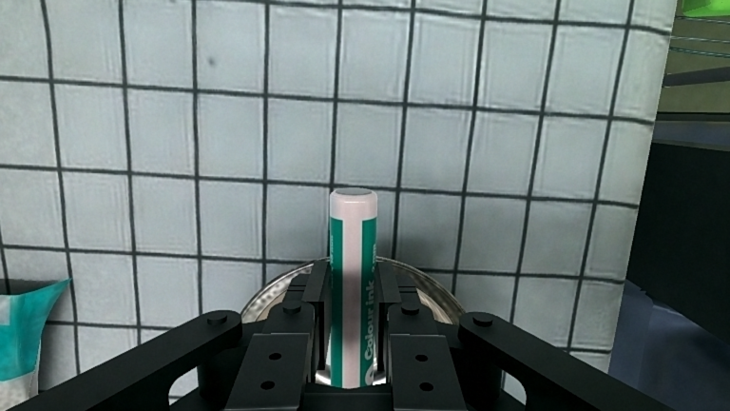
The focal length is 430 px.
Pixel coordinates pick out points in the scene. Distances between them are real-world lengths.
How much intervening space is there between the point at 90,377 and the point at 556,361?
9.7 cm

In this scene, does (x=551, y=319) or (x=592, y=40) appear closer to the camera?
(x=592, y=40)

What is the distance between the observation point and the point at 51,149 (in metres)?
0.24

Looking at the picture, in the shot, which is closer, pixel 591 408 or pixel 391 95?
pixel 591 408

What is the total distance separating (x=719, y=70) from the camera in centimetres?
66.6

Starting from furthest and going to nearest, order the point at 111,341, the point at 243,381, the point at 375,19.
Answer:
the point at 111,341 > the point at 375,19 > the point at 243,381

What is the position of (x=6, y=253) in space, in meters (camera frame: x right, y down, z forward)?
(-0.211, 0.028, 0.252)

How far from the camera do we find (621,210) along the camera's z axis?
25.1 cm

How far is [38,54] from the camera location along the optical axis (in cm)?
22.8

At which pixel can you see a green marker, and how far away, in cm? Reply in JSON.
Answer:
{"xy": [352, 272], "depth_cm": 14.5}

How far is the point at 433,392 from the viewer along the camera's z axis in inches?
2.93

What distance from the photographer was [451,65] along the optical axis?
0.23 meters

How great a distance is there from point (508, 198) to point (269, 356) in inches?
7.75

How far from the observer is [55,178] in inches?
9.55

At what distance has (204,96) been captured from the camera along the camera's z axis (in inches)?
9.21

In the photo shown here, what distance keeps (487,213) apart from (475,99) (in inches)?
2.58

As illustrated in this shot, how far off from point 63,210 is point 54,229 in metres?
0.01

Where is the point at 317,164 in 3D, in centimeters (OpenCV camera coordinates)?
(-2.7, -2.4, 24.4)
